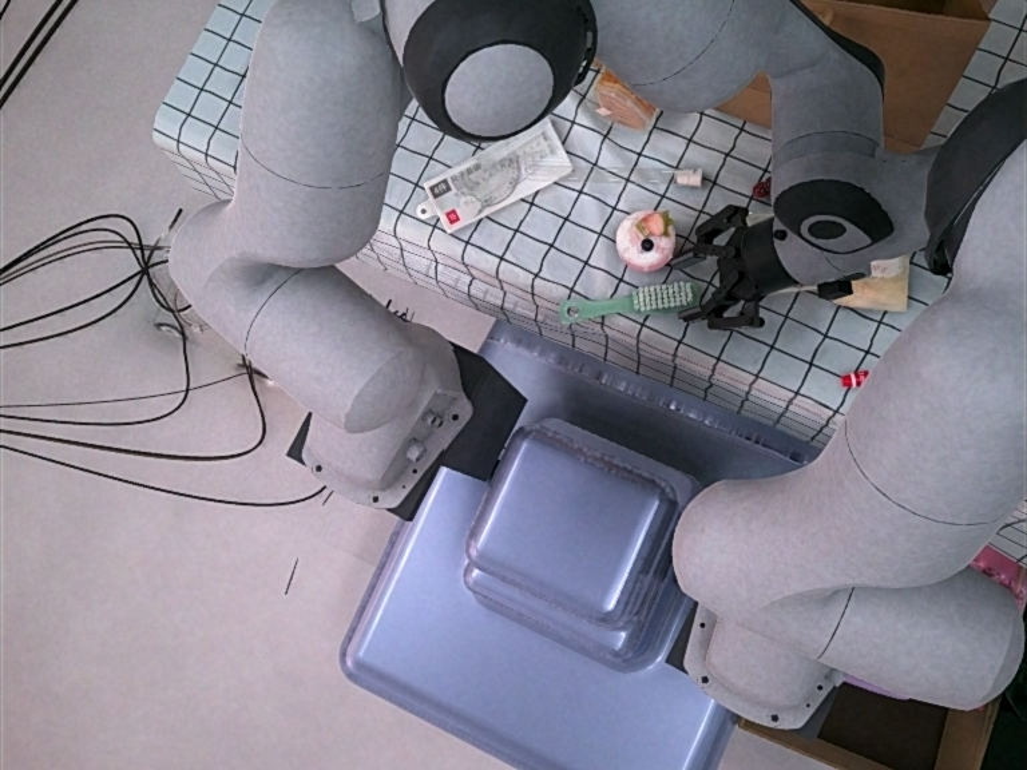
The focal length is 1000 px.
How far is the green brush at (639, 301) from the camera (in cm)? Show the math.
Physical size ≈ 16.6 cm
Endpoints: (559, 313), (700, 293)
Size in pixels = √((700 − 559)² + (313 − 293)²) = 142 px
Depth = focal length × physical size / size in pixels = 1000 × 16.6 / 142 = 116.9 cm
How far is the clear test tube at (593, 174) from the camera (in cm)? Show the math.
Physical size ≈ 19.7 cm
Endpoints: (524, 172), (689, 177)
Size in pixels = √((689 − 524)² + (177 − 172)²) = 165 px
Depth = focal length × physical size / size in pixels = 1000 × 19.7 / 165 = 119.4 cm
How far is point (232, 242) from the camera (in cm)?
76.6
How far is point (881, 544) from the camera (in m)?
0.598
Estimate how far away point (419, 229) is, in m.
1.237
